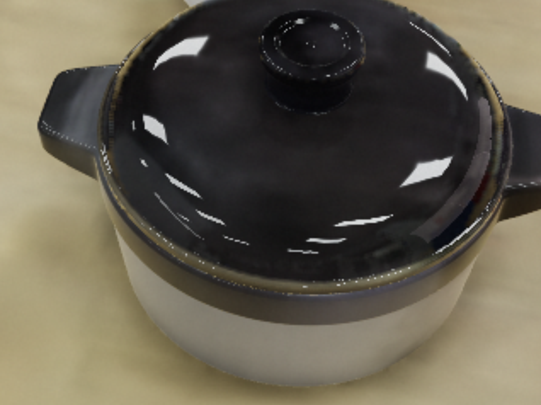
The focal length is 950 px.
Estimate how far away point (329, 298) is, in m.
0.248
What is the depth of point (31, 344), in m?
0.297
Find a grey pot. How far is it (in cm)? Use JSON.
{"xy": [339, 337], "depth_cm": 26.6}
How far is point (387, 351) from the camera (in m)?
0.284
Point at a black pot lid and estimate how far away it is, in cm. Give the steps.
Pixel: (237, 114)
Opposite edges: (96, 138), (511, 138)
Size in pixels = 511 − 96 = 415 px
Real size ≈ 12.0 cm
Distance = focal length × real size / size in pixels = 950 × 12.0 / 415 = 27.5 cm
